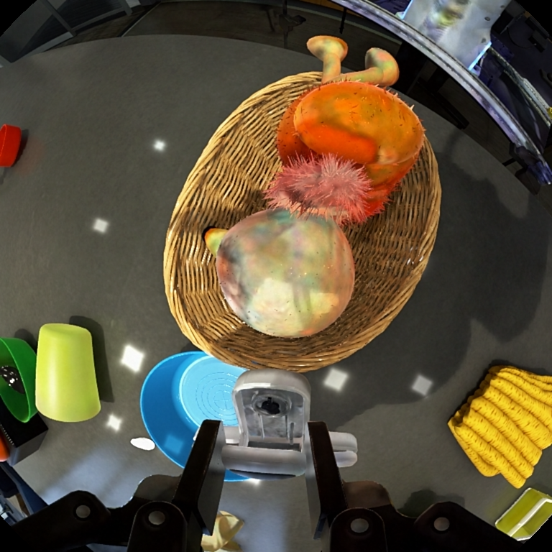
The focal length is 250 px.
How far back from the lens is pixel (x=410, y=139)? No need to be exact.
11 cm
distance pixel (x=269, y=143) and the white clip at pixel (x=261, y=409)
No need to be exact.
19 cm
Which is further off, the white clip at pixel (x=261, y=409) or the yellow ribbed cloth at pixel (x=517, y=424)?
the yellow ribbed cloth
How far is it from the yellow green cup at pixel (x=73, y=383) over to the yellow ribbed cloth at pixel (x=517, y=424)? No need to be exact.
45 cm
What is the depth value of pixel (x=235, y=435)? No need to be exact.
11 cm
